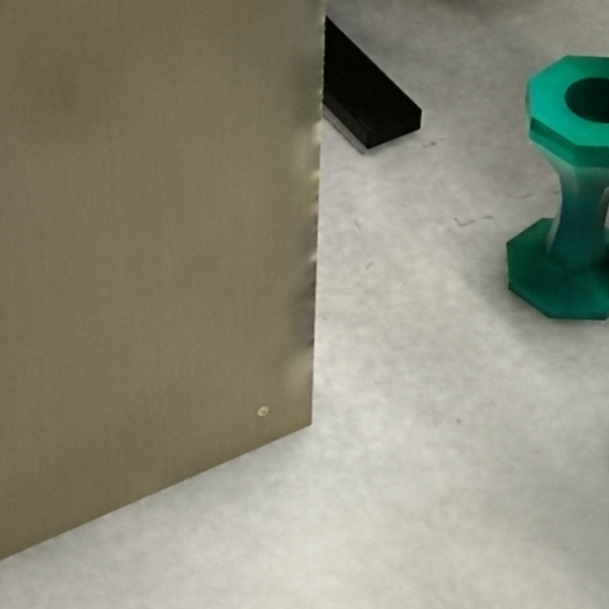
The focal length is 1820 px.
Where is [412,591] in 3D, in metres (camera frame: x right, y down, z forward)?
(0.088, 0.232, 1.483)

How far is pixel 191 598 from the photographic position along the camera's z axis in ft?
4.841

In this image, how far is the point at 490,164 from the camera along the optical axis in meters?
1.849

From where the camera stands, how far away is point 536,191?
5.978 feet

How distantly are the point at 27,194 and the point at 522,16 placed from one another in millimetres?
925

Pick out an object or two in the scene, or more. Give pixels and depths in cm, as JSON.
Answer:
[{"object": "green stand", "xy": [592, 275], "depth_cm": 170.1}]

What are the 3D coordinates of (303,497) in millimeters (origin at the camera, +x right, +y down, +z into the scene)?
(-1, 163, 1548)

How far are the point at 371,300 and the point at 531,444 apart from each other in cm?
22.1

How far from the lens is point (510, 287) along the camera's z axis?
172.0 cm

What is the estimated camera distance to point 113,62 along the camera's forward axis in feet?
3.974

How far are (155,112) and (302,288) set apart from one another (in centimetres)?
26.3

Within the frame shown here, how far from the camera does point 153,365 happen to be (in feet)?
4.717

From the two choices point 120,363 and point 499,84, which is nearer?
point 120,363

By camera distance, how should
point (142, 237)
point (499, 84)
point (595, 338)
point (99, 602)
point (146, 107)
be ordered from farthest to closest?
point (499, 84) > point (595, 338) > point (99, 602) > point (142, 237) > point (146, 107)

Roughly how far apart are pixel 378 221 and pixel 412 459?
300 mm

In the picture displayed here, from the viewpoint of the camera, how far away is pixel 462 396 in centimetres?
162.9

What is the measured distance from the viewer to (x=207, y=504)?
1.542m

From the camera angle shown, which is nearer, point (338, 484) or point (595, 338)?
point (338, 484)
